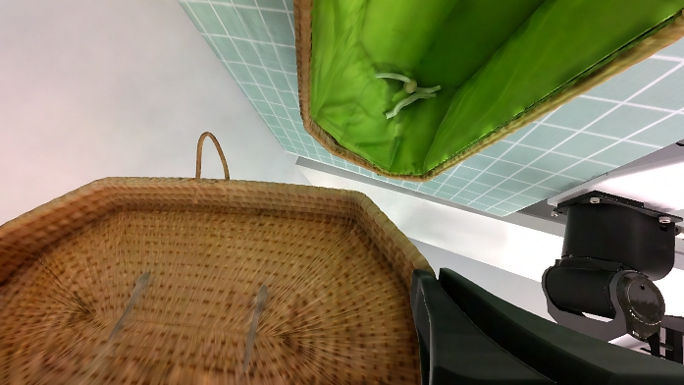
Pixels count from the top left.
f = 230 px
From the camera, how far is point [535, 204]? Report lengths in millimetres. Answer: 1129 millimetres
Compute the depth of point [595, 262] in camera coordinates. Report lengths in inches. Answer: 12.7 inches
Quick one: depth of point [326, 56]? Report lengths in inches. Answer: 6.9 inches
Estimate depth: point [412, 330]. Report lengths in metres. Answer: 0.123 metres
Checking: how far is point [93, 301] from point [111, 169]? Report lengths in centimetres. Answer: 24.2 centimetres
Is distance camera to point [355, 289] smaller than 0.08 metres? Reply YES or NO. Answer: NO
